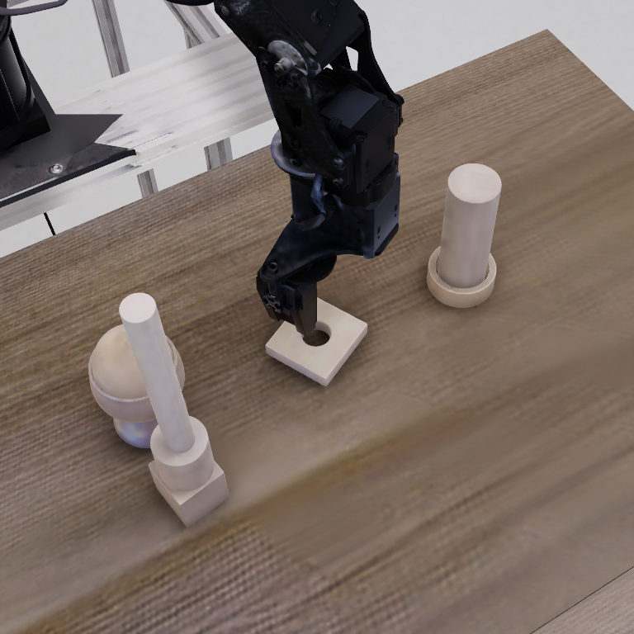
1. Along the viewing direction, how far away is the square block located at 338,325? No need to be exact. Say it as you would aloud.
twenty-four inches
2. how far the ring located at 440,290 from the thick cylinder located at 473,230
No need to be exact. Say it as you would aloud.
two inches
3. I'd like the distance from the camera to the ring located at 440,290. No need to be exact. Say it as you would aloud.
twenty-four inches
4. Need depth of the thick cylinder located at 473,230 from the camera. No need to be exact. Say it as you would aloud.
twenty-two inches
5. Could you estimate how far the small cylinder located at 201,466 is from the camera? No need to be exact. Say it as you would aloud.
twenty inches
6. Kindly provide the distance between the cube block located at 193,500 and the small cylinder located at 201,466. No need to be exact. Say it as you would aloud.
one inch
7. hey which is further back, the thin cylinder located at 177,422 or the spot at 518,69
the spot at 518,69
